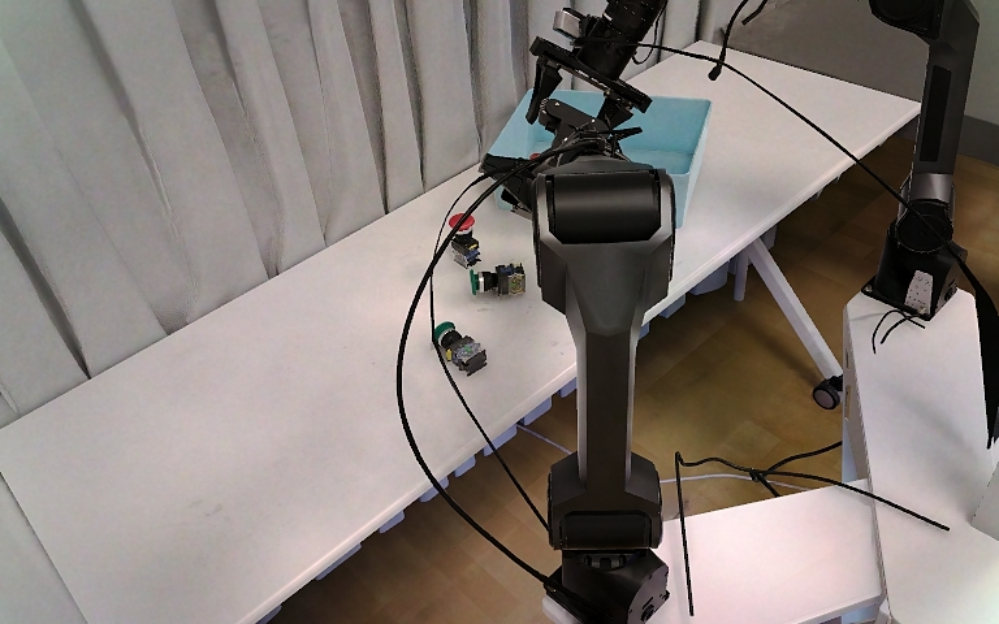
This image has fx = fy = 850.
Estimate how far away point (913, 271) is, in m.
1.049
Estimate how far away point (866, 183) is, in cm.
259.9
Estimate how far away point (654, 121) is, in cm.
144.8
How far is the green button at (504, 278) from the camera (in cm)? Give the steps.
Real size ≈ 7.9 cm
Edge pixels: (469, 282), (525, 277)
Size in pixels = √((525 − 469)² + (282 − 277)²) = 56 px
Distance = focal length × real size / size in pixels = 850 × 7.9 / 56 = 119.9 cm
